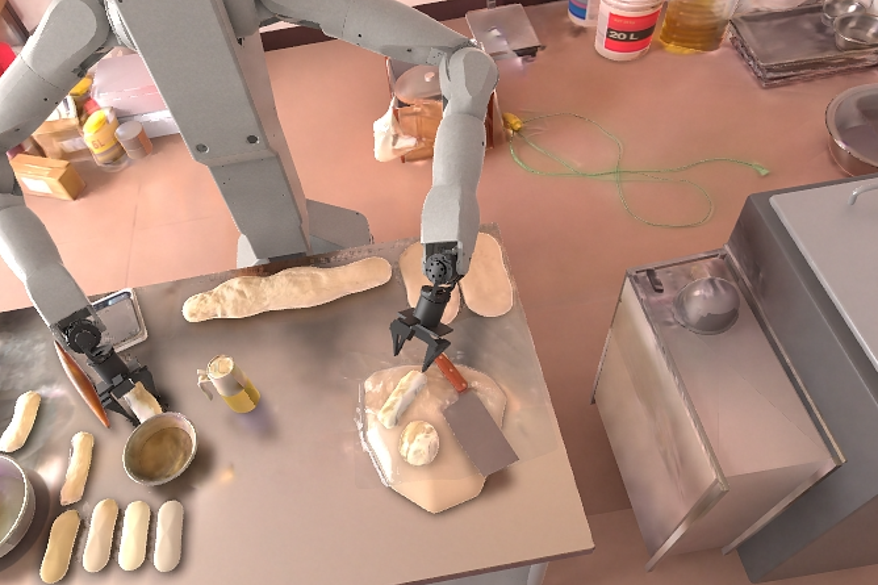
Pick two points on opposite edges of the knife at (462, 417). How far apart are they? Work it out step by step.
Physical size: about 8.6 cm
Endpoints: (449, 426), (483, 404)
Size in the image = sqrt((483 - 449)^2 + (426 - 404)^2) = 40 px
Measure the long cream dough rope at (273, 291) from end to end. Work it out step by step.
Physical size: about 52.2 cm
Endpoints: (184, 305), (391, 273)
Size in the image = sqrt((391 - 184)^2 + (305 - 273)^2) = 209 px
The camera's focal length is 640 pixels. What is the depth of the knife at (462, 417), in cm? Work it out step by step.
Depth = focal length * physical size / size in the image = 640 * 8.6 / 40 = 137.6 cm
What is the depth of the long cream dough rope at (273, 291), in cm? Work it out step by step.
Depth = focal length * physical size / size in the image = 640 * 52.2 / 209 = 159.8 cm
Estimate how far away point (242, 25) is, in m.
1.332
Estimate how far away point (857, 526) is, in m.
1.389
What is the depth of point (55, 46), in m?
1.321
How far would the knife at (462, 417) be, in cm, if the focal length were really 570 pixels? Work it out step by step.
Depth = focal length * physical size / size in the image = 570 * 8.6 / 40 = 122.5 cm
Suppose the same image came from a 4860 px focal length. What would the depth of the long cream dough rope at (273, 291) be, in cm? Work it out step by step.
Depth = focal length * physical size / size in the image = 4860 * 52.2 / 209 = 1213.8 cm
